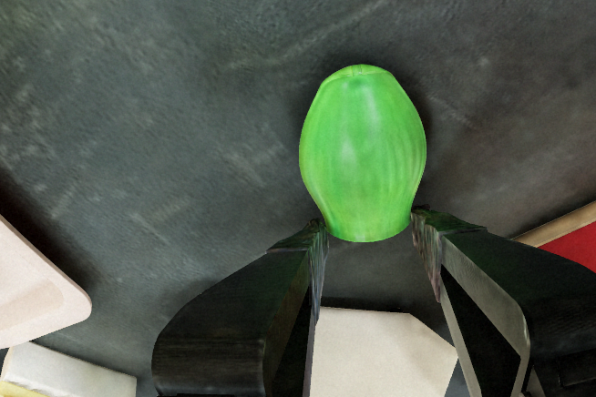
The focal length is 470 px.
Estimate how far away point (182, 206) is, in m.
0.14
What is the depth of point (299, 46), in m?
0.11
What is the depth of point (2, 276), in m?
0.15
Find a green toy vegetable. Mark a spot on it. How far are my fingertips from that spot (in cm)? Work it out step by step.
Where the fingertips would meet: pixel (368, 222), depth ~ 14.9 cm
Green toy vegetable: pixel (346, 182), depth ~ 12.1 cm
Ahead = object depth - fingertip depth = 12.1 - 14.9 = -2.8 cm
Right of the fingertips ~ -0.6 cm
Down from the fingertips ~ -1.1 cm
Distance = sqrt(ahead**2 + right**2 + down**2) = sqrt((-2.8)**2 + (-0.6)**2 + (-1.1)**2) = 3.1 cm
